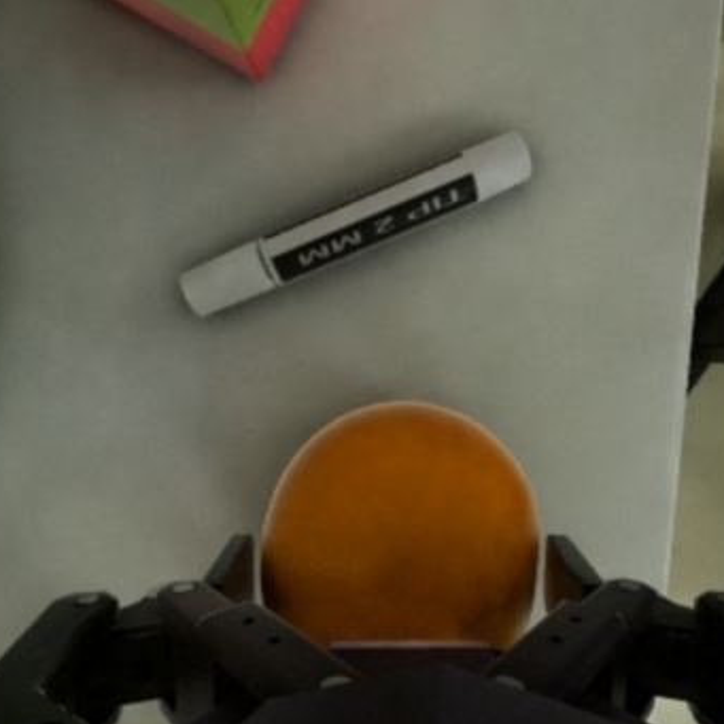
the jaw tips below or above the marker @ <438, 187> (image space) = below
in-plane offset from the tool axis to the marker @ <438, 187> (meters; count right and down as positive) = [0.013, -0.115]
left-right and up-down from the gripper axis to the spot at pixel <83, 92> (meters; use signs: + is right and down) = [-0.107, -0.151]
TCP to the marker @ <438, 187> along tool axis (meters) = 0.012
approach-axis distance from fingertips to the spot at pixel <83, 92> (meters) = 0.029
